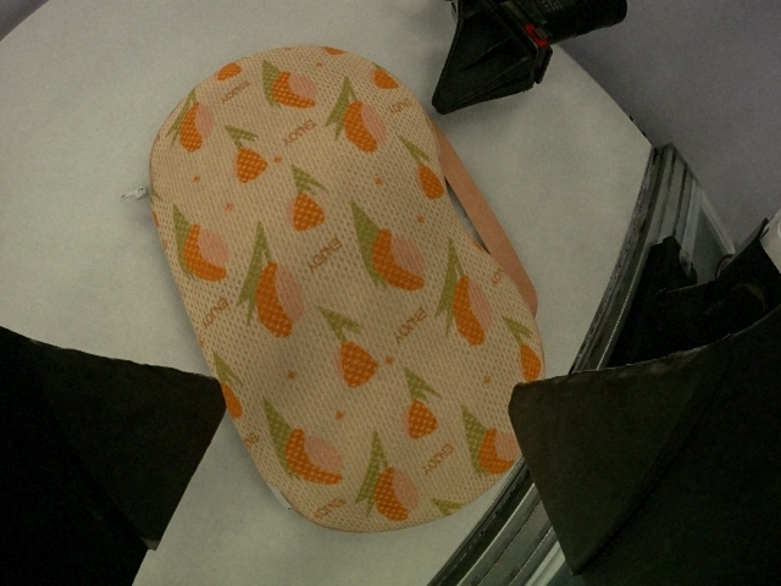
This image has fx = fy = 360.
With respect to the gripper tips, the lateral displacement of the point at (x=321, y=9) is 5.9 cm to the left.
The point at (x=273, y=420) is located 9.7 cm from the end effector's fingertips.
The depth at the point at (x=321, y=9) is 27.0 cm.
In the camera picture, the vertical way to aim at the point at (x=321, y=9) is up.
In the pointing direction, the distance still to close between the jaws and the point at (x=330, y=524) is 2.2 cm.
In the tool frame, the point at (x=330, y=524)'s up/down displacement from the approach line is 12.8 cm down.
